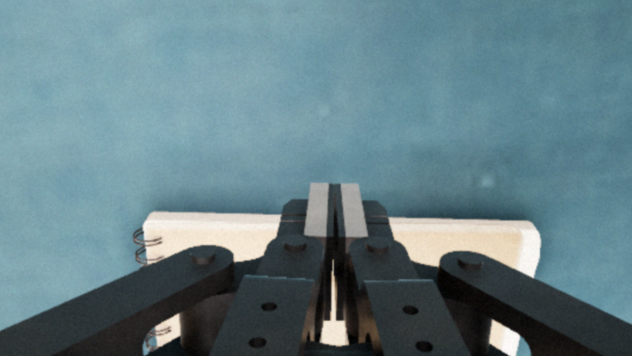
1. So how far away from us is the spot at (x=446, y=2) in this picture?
From the viewpoint of this photo, the spot at (x=446, y=2) is 19 centimeters away.
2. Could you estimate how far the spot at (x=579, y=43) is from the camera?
The spot at (x=579, y=43) has a depth from the camera of 19 centimeters.
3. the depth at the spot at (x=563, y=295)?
Looking through the camera, the spot at (x=563, y=295) is about 10 centimeters away.
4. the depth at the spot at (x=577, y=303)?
The camera sees the spot at (x=577, y=303) at a depth of 10 centimeters.
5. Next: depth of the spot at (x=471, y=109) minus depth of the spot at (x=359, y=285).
With the spot at (x=359, y=285) set to zero depth, the spot at (x=471, y=109) sits at 10 centimeters.
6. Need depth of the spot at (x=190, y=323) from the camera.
The camera sees the spot at (x=190, y=323) at a depth of 11 centimeters.
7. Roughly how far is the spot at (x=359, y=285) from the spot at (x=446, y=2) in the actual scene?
As the crow flies, the spot at (x=359, y=285) to the spot at (x=446, y=2) is 12 centimeters.
